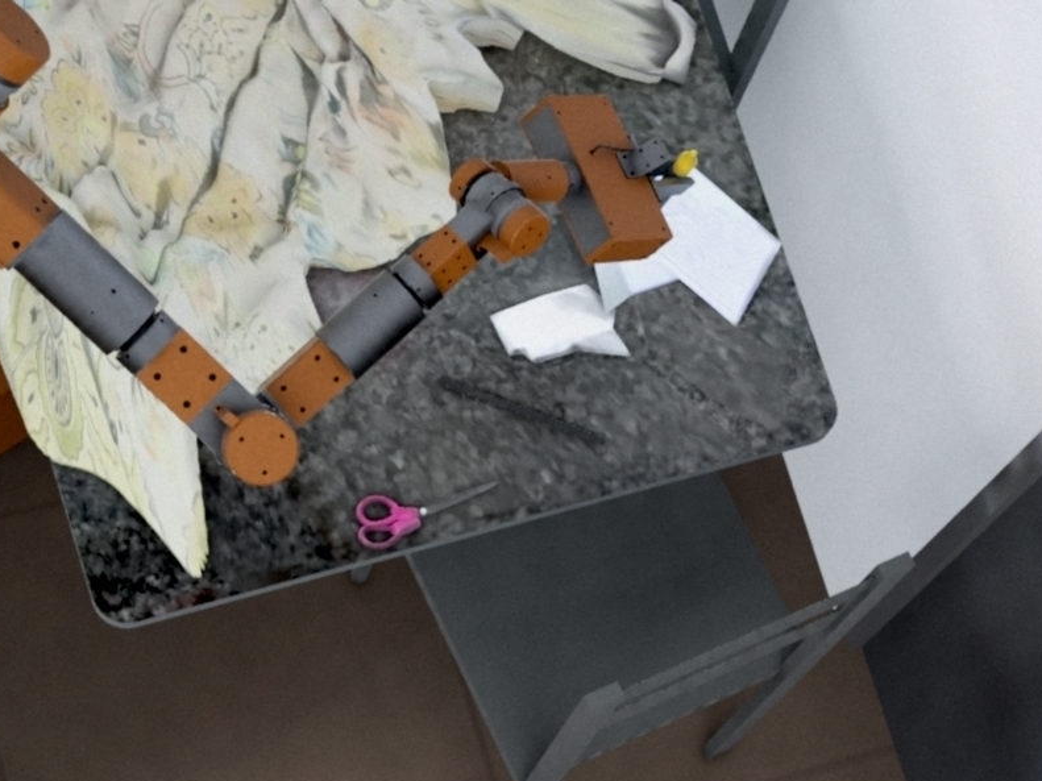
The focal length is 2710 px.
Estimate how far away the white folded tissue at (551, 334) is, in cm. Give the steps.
True size ≈ 12.0 cm
Opposite edges: (505, 347), (613, 318)
Size in the image = sqrt((613 - 505)^2 + (347 - 318)^2) = 112 px
Depth = focal length * true size / size in the image = 2710 * 12.0 / 112 = 290.4 cm
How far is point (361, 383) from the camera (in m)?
2.776
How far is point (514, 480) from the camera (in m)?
2.780
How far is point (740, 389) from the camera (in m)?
2.846
